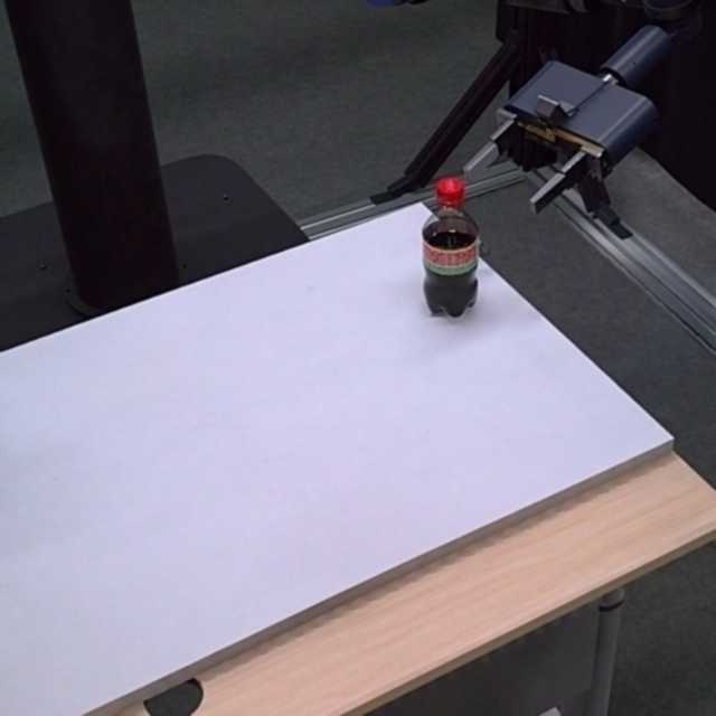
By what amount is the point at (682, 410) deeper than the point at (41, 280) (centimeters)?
30 centimetres.
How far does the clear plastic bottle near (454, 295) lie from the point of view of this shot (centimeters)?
142 centimetres.
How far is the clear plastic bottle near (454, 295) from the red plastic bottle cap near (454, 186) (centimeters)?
13 centimetres.
